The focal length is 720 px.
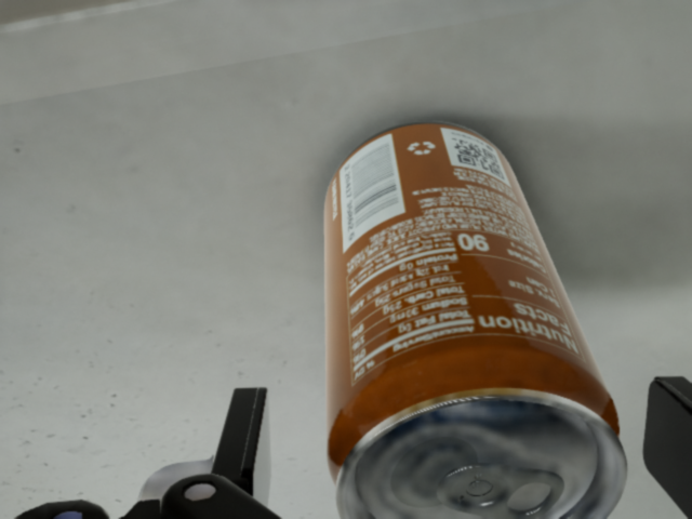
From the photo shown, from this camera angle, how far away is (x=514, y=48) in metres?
0.191

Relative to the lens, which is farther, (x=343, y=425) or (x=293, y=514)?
(x=293, y=514)

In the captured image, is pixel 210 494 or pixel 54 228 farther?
pixel 54 228

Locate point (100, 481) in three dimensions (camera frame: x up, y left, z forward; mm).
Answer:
(-90, 100, 294)

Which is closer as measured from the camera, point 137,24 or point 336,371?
point 336,371

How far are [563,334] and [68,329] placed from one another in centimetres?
17.4

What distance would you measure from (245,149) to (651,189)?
0.401ft

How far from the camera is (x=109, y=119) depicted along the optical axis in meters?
0.200

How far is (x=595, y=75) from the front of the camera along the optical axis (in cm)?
19.7

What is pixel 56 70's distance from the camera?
0.628ft

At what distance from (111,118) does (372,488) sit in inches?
4.91

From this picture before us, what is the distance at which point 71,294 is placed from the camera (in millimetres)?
236

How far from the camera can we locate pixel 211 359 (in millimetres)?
255

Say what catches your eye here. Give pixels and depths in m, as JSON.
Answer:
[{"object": "orange can", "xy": [495, 347], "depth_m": 0.125}]

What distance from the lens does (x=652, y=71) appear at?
0.645ft

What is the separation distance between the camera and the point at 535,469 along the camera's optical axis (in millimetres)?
133

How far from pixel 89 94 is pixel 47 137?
0.019 meters

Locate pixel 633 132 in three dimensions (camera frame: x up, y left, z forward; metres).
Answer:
(0.036, -0.082, 0.207)
